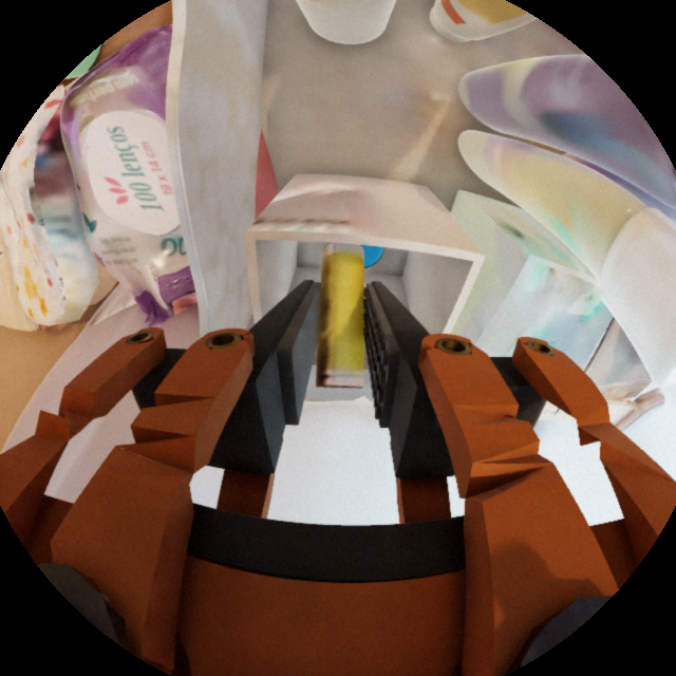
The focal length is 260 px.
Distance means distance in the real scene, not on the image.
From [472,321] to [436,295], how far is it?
0.94 inches

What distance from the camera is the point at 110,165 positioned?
9.2 centimetres

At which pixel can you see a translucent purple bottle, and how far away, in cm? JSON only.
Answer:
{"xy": [491, 101], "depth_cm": 6.5}

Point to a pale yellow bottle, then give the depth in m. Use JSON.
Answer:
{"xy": [537, 173], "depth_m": 0.054}

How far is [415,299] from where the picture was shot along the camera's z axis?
0.484 ft

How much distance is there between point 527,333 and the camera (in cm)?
9.2

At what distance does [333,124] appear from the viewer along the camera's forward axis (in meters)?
0.111

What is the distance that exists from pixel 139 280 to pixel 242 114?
0.143 m

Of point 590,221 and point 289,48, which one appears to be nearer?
point 590,221

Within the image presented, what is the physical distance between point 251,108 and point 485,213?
131 mm

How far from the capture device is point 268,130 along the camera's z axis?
11.3 centimetres

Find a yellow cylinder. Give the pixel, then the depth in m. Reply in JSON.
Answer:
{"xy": [344, 367], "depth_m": 0.094}

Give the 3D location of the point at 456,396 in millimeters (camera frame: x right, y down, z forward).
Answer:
(13, 6, 26)

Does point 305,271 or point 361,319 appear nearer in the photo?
point 361,319

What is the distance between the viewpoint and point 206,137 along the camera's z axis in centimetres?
6.7

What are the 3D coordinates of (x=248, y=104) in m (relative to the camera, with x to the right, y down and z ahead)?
(-0.044, -0.116, 0.087)

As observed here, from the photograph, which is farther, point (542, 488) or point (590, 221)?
point (590, 221)

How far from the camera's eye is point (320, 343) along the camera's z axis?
0.100 metres

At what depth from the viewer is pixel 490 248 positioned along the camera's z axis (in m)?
0.101
